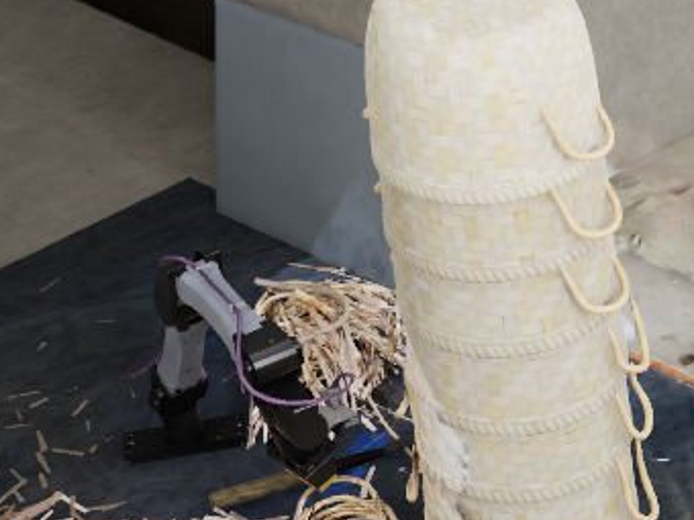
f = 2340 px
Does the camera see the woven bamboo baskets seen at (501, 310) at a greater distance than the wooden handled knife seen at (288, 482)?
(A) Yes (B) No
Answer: B
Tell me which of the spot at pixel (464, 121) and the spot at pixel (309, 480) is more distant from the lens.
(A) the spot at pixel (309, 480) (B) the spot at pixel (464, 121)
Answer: A
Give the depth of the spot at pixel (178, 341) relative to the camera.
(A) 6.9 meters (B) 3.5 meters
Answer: B
